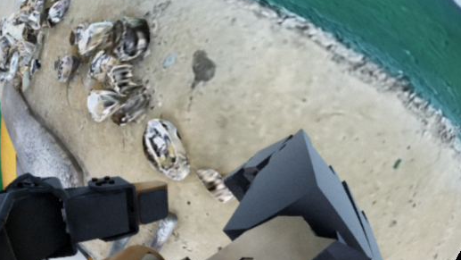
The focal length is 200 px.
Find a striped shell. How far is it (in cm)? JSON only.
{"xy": [218, 186], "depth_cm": 17.7}
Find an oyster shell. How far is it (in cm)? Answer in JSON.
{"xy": [127, 111], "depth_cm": 21.9}
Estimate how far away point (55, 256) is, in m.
0.065
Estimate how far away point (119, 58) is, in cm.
21.6
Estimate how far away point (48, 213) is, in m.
0.069
